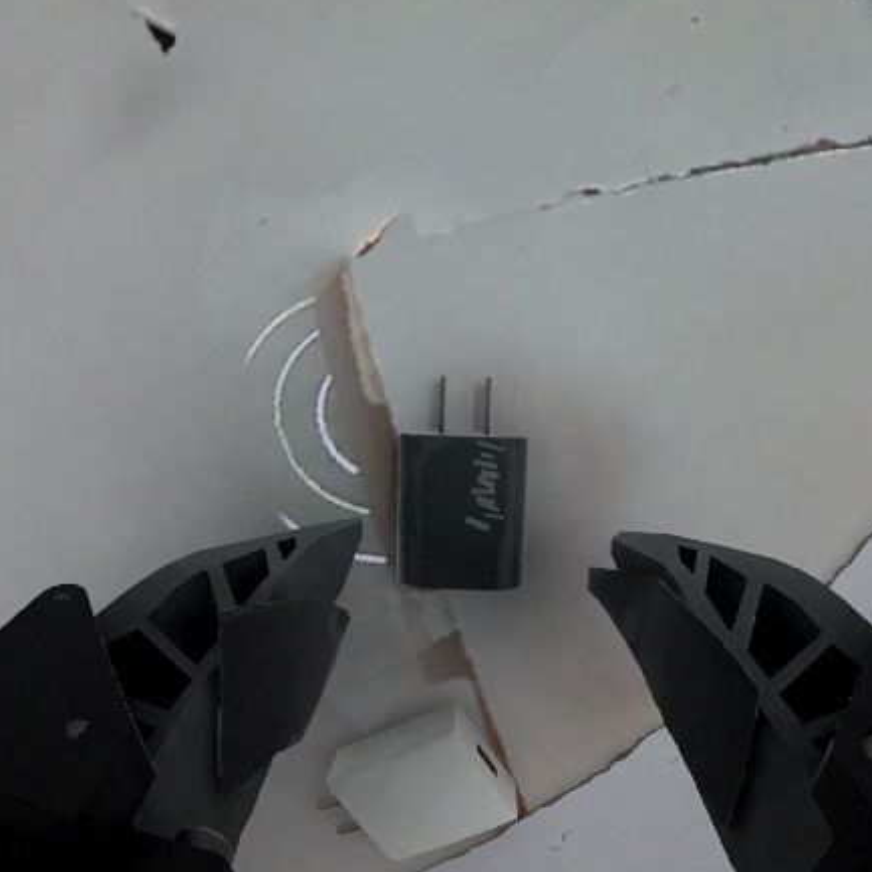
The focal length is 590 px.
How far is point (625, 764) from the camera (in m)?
0.170
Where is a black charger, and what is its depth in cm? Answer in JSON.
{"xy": [446, 548], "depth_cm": 15.4}
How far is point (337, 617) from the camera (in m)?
0.100
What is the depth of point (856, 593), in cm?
17.4
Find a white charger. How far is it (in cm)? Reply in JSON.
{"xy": [444, 766], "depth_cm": 14.9}
